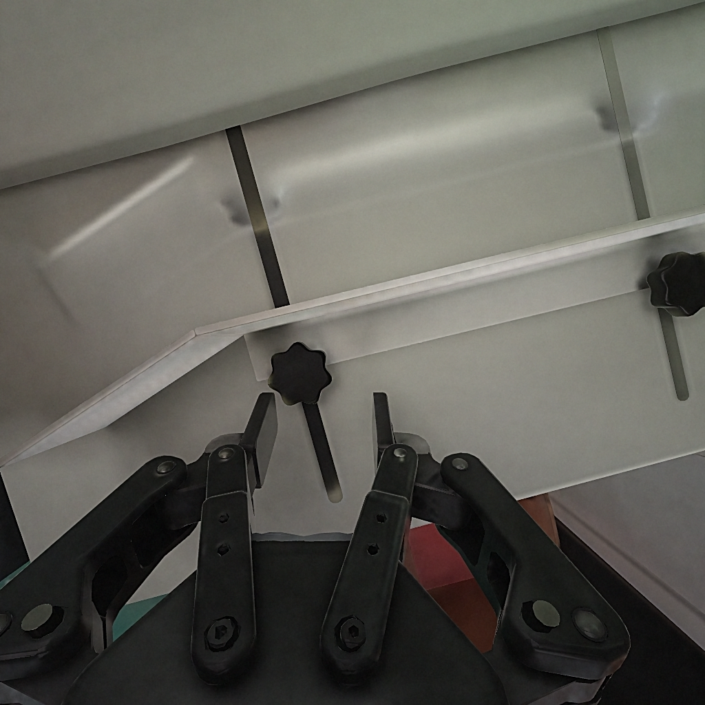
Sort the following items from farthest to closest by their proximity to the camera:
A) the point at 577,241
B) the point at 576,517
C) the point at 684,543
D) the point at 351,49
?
the point at 576,517, the point at 684,543, the point at 351,49, the point at 577,241

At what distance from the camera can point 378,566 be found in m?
0.082

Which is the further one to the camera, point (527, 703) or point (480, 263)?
point (480, 263)

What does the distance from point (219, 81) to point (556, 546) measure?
228 mm

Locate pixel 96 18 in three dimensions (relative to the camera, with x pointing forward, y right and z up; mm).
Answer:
(174, -122, 158)

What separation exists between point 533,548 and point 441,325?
0.124 m

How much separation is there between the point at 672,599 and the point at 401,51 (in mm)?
660

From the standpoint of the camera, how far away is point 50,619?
3.01 inches

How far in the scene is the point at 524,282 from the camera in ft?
0.641

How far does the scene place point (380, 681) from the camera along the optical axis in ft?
0.225

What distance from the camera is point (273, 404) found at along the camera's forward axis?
0.530 ft

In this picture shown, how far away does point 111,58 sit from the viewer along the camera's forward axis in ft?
0.574

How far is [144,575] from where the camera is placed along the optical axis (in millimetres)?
109

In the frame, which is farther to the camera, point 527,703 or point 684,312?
point 684,312

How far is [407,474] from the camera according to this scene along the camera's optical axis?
11.3 centimetres

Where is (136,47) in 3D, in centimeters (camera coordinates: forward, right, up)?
(17.5, -10.3, 14.5)

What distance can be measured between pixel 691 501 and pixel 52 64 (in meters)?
0.621
